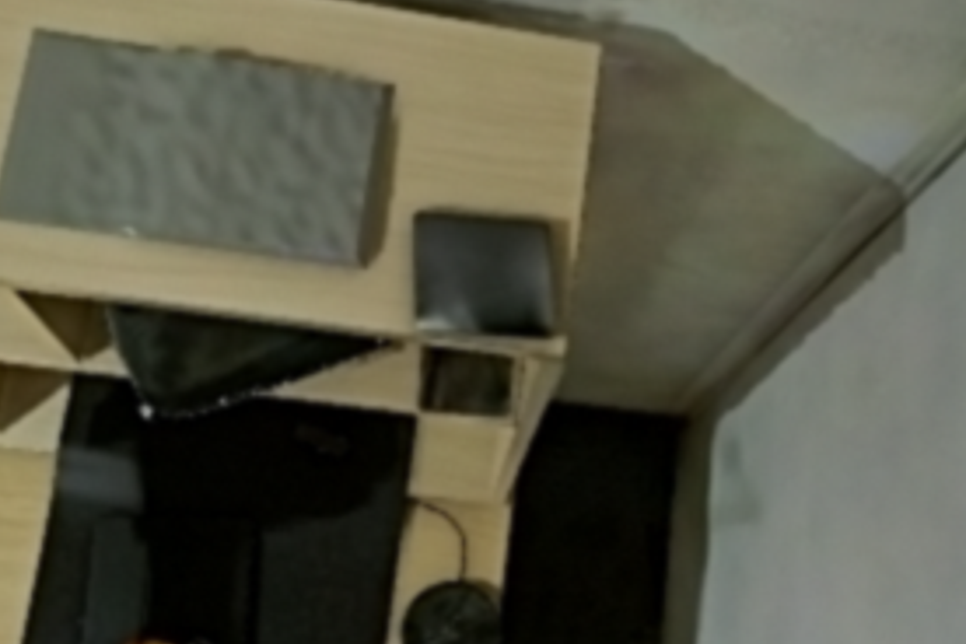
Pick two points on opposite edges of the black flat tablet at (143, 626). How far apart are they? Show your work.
Real size ≈ 17.8 cm
Edges: (84, 622), (244, 634)
Size in the image = √((244 − 84)² + (634 − 622)²) = 160 px
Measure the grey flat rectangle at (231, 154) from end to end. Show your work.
Real size ≈ 25.7 cm
Edges: (11, 123), (381, 176)
Size in the image = √((381 − 11)² + (176 − 123)²) = 374 px
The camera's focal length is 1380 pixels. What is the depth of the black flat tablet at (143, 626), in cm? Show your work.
Distance = focal length × real size / size in the image = 1380 × 17.8 / 160 = 153.5 cm
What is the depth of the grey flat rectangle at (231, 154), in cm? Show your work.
Distance = focal length × real size / size in the image = 1380 × 25.7 / 374 = 94.8 cm
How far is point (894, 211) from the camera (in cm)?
144.3
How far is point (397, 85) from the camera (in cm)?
103.5
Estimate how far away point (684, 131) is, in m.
1.33
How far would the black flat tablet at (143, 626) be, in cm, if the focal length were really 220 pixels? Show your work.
Distance = focal length × real size / size in the image = 220 × 17.8 / 160 = 24.5 cm
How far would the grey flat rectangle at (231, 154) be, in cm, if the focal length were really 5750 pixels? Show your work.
Distance = focal length × real size / size in the image = 5750 × 25.7 / 374 = 395.1 cm
